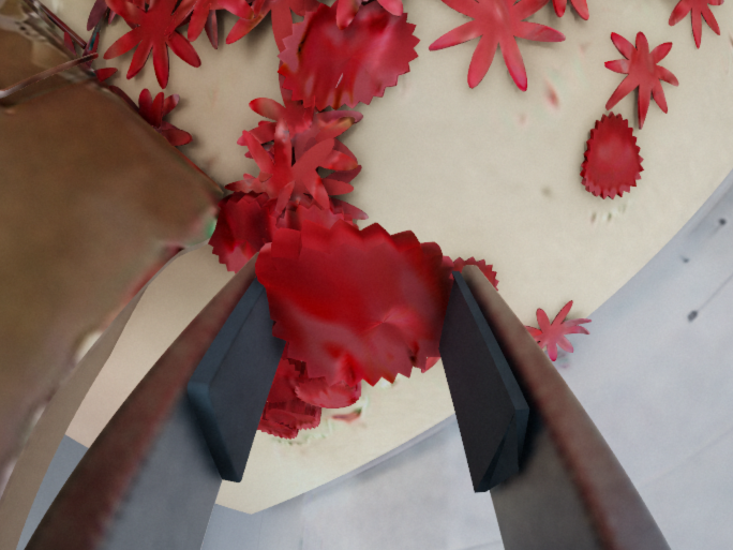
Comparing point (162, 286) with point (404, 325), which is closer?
point (404, 325)

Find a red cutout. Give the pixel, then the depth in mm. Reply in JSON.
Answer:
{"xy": [504, 21], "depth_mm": 113}

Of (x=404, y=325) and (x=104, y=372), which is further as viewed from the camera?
(x=104, y=372)

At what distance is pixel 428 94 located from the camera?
0.140 m

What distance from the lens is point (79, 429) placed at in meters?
0.449

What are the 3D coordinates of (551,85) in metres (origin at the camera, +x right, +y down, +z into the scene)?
(0.086, -0.089, 0.130)

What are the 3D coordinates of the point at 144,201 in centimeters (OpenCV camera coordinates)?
(-9.4, -3.1, 12.3)

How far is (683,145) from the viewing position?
13.4 cm

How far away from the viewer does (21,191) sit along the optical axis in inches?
3.04

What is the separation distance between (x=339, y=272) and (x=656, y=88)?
7.40 inches

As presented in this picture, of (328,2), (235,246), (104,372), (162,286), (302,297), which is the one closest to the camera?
(302,297)

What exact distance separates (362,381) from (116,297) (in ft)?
0.674

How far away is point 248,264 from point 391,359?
0.041 m

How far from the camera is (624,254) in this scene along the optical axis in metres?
0.185

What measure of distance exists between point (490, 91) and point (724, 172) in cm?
18.7

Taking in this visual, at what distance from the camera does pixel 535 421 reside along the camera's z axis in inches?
1.44

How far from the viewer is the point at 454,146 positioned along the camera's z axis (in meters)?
0.154

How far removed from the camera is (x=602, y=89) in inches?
4.98
